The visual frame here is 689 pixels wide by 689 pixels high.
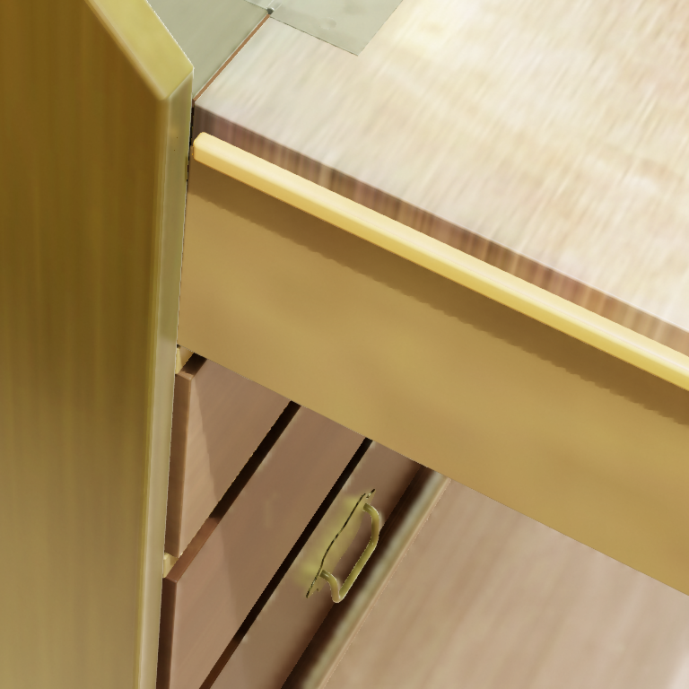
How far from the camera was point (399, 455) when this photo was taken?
1218 mm

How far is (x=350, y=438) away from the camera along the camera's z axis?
3.468 ft

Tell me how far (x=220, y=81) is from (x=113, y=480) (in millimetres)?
205

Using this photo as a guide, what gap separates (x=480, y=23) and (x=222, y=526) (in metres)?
0.31

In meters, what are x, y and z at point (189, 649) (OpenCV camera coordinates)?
(-0.074, 0.147, 0.928)

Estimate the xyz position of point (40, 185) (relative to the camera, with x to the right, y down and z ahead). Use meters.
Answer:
(-0.104, -0.055, 0.663)

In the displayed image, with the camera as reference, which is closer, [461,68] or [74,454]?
[461,68]

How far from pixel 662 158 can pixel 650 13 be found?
7.2 centimetres

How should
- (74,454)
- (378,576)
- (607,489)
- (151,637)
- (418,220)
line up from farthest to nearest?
(378,576)
(151,637)
(74,454)
(607,489)
(418,220)

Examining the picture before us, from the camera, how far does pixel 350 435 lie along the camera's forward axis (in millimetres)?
1054

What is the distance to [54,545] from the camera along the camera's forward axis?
2.733 feet

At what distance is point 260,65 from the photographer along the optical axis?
2.099 feet

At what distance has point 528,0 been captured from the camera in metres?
0.68

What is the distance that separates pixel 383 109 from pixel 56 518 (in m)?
0.27

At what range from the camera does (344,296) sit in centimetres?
65.7

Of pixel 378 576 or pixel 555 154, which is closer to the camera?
pixel 555 154

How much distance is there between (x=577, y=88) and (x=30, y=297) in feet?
0.71

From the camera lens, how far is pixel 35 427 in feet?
2.54

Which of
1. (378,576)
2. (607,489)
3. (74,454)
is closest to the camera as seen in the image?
(607,489)

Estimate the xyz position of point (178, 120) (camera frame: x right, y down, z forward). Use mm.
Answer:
(-54, -72, 621)

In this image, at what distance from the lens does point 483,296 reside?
2.045 ft

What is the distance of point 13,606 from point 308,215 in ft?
1.09

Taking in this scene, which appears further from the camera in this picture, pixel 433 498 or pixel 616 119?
pixel 433 498
